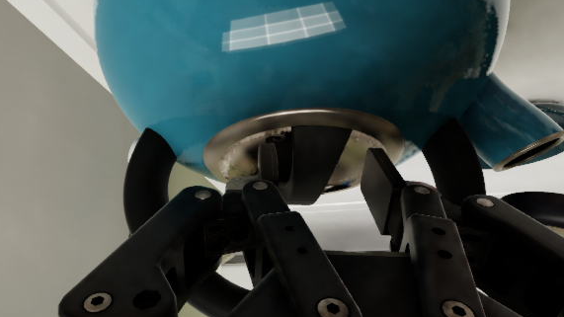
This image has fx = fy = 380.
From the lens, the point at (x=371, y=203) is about 16.0 cm away.
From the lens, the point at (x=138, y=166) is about 16.9 cm away.
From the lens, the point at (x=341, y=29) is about 12.6 cm away.
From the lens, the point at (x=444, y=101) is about 16.1 cm away.
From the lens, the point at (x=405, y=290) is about 9.0 cm away.
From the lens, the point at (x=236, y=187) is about 13.4 cm away.
